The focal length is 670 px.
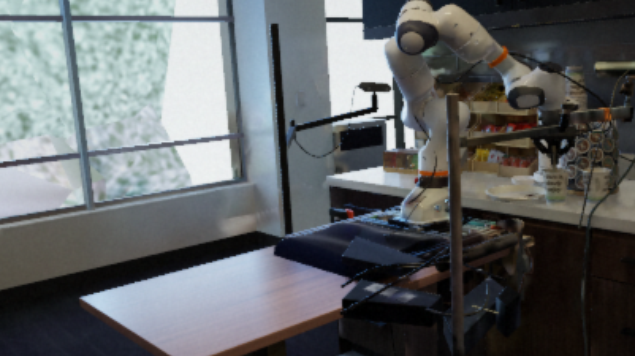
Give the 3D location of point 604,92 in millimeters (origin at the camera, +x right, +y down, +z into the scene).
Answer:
(1109, -331, 2558)

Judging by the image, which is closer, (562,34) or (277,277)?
(277,277)

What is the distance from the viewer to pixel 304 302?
1639mm

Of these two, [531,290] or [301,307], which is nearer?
[301,307]

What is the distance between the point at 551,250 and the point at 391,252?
69.0 centimetres

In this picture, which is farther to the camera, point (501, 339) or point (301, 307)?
point (501, 339)

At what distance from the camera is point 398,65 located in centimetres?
201.5

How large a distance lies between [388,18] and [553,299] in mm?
1433

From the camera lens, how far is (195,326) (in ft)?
5.054

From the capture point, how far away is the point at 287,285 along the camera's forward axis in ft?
5.839

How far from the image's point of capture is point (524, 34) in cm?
280.3

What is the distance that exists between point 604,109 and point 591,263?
688 mm

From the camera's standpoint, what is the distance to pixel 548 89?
6.483 feet

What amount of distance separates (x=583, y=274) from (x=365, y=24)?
1579 mm

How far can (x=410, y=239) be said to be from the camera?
192.2 cm

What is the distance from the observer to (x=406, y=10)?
195.0 cm

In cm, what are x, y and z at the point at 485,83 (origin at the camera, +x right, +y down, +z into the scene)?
(75.2, -42.6, 298.3)
